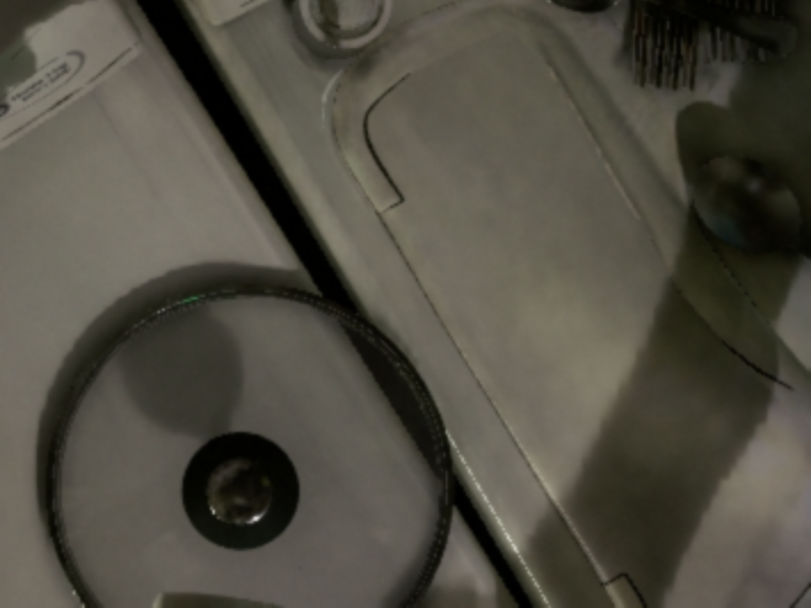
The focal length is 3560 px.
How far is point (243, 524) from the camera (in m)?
1.611
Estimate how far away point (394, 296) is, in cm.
166.7
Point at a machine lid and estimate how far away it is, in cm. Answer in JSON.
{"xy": [515, 149], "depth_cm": 166.3}
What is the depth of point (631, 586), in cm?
165.1
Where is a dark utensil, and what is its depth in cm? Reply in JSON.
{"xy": [777, 44], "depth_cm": 164.9}
